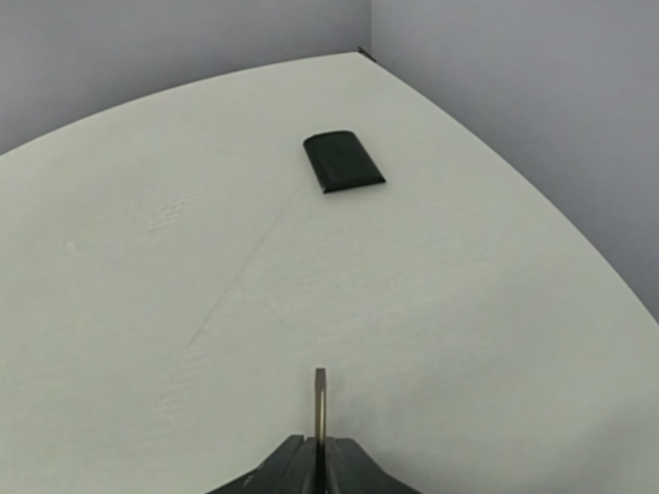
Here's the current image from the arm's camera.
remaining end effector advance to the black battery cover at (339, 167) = 167 mm
